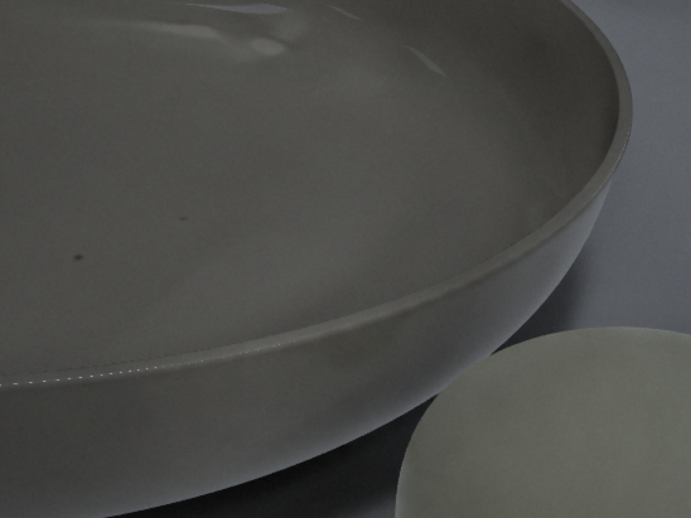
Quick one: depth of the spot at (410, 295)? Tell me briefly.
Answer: I'd estimate 0.153 meters.
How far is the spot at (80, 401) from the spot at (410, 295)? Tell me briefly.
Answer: Best guess: 0.040 meters.
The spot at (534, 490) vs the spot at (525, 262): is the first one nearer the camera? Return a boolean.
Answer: true
